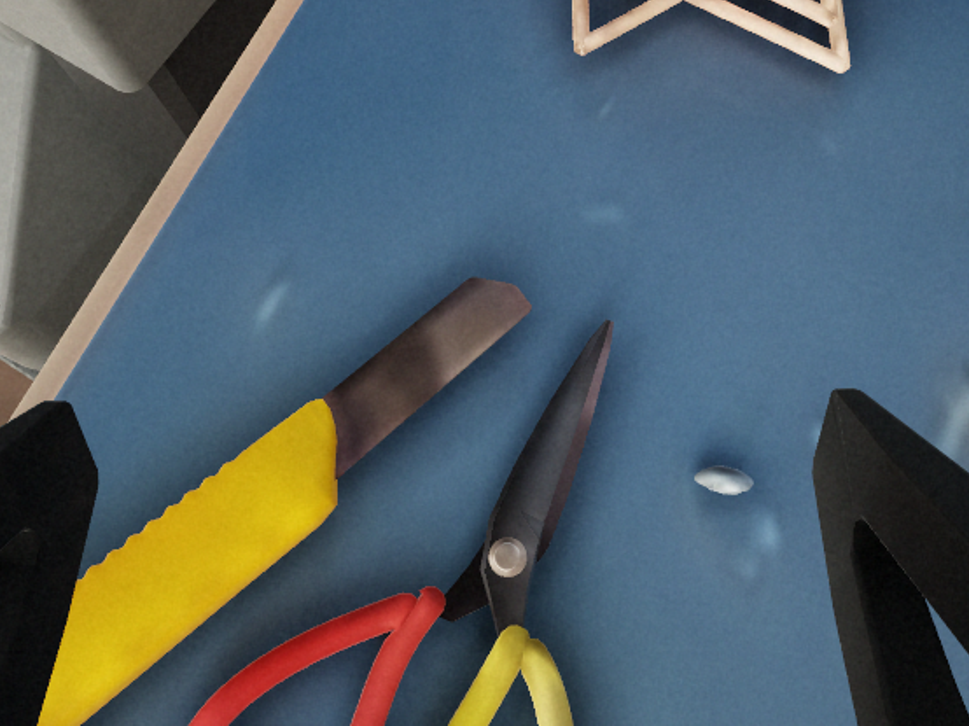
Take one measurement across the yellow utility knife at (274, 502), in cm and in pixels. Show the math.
Actual size ≈ 2.5 cm
Edges: (236, 457), (304, 538)
Size in the image = √((304 − 236)² + (538 − 457)²) = 106 px
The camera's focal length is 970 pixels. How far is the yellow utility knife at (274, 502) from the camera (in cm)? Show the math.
Distance from the camera = focal length × actual size ÷ size in the image = 970 × 2.5 ÷ 106 = 22.9 cm
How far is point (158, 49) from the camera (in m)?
0.482
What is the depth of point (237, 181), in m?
0.271
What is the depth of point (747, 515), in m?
0.242
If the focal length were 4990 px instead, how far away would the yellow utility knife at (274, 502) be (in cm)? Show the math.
Distance from the camera = focal length × actual size ÷ size in the image = 4990 × 2.5 ÷ 106 = 117.7 cm
